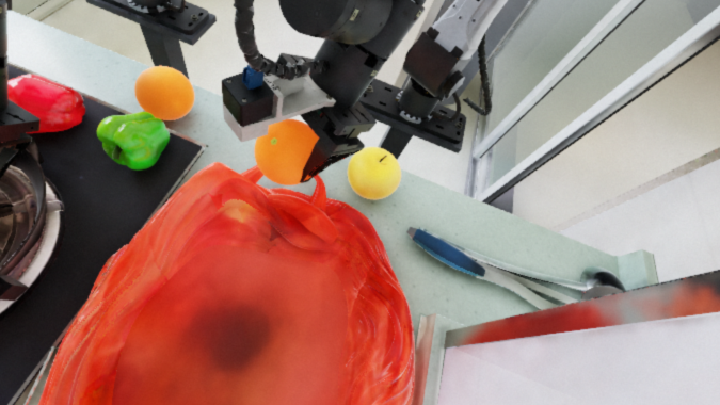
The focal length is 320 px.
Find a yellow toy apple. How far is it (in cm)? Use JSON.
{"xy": [381, 175], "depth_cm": 44.5}
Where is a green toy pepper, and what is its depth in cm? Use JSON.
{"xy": [147, 135], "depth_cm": 40.3}
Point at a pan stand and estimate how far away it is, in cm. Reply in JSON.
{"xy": [0, 284], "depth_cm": 30.9}
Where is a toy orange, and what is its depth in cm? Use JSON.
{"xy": [152, 87], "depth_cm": 44.2}
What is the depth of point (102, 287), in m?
0.310
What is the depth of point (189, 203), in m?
0.397
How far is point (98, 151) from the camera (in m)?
0.444
